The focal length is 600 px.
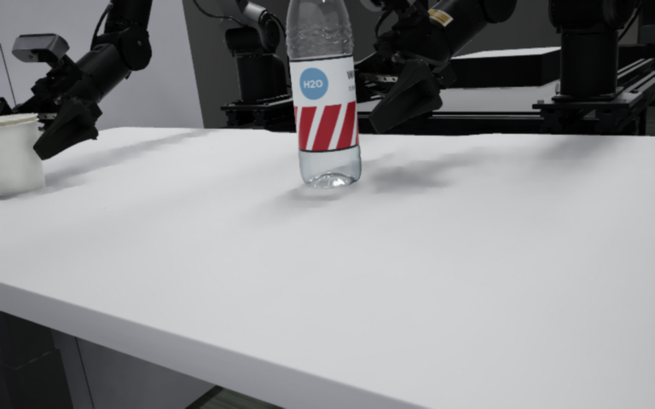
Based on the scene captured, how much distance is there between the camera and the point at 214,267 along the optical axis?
1.362 feet

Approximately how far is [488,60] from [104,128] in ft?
2.811

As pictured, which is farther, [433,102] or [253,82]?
[253,82]

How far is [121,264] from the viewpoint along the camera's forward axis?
1.438 feet

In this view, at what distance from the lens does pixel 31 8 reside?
1.106 m

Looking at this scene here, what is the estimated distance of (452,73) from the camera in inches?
22.94

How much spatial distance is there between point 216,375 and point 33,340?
0.820 m

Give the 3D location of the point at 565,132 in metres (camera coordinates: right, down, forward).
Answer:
(0.368, -0.111, 0.922)

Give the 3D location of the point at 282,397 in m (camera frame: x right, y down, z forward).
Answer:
(-0.022, 0.094, 0.290)

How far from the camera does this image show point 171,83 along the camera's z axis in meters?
1.396

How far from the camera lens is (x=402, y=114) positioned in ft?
1.932

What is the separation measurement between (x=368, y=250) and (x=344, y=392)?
16.6 cm

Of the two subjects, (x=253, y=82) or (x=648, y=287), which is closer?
(x=648, y=287)

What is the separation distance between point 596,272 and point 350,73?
31.2 centimetres

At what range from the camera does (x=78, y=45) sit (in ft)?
3.909

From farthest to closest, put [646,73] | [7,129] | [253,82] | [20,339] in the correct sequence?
[646,73] > [253,82] > [20,339] > [7,129]

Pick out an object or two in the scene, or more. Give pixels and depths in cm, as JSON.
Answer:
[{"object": "clear water bottle", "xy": [317, 28], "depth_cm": 55.2}]

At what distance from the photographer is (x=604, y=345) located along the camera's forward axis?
0.905ft
